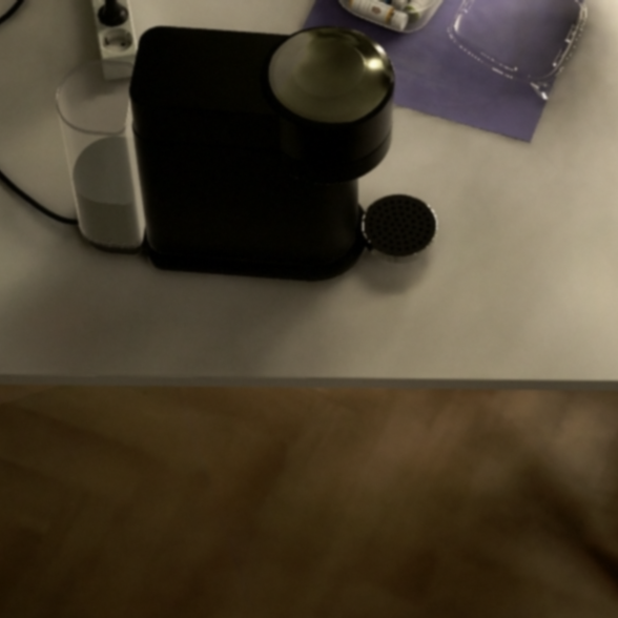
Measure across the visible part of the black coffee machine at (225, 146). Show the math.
Real size ≈ 27.2 cm
Edges: (133, 139), (383, 158)
Apparent size = √((383 − 133)² + (158 − 139)²) = 251 px
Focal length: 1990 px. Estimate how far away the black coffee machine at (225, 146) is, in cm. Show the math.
Depth = focal length × real size ÷ apparent size = 1990 × 27.2 ÷ 251 = 215.6 cm
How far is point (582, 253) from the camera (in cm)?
238.6
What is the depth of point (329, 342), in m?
2.31
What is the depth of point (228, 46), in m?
2.15
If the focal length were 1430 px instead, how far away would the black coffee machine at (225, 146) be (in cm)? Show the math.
Depth = focal length × real size ÷ apparent size = 1430 × 27.2 ÷ 251 = 155.0 cm
